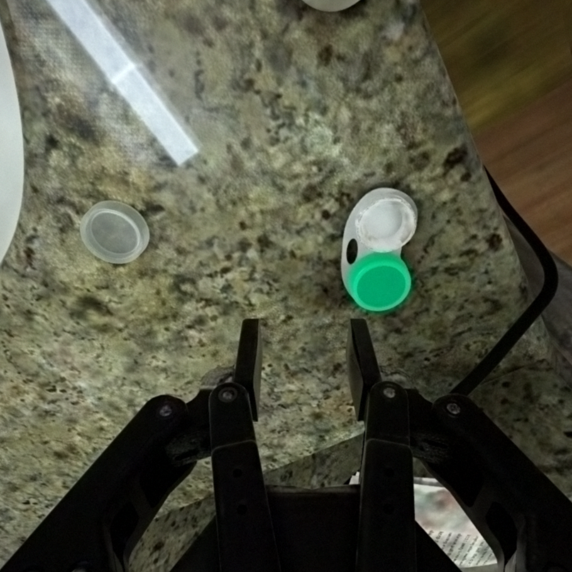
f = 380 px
### Who's closer to the camera, the spot at <344, 143> or the power cord seen at <546, 259>?
A) the power cord seen at <546, 259> B) the spot at <344, 143>
B

### Who's closer to the camera, the spot at <38, 54> or the spot at <411, 545>?
A) the spot at <38, 54> B) the spot at <411, 545>
B

### Who's closer to the camera, the spot at <455, 265> or the spot at <477, 448>?
A) the spot at <477, 448> B) the spot at <455, 265>
A

### Who's closer to the camera, the spot at <387, 531> or the spot at <16, 201>?
A) the spot at <387, 531> B) the spot at <16, 201>
A

### Any idea how far the spot at <16, 201> is from the spot at <38, 54>?
A) 3.7 centimetres B) 16.0 centimetres C) 7.7 centimetres
B

### Roughly how far is the power cord seen at <546, 259> from the spot at <411, 545> in the actual scene?
A) 10.1 centimetres B) 20.6 centimetres C) 5.0 centimetres
B

### The spot at <477, 448> and the spot at <344, 143>: distance?
A) 7.7 centimetres B) 13.1 centimetres C) 22.5 centimetres D) 38.5 centimetres
B

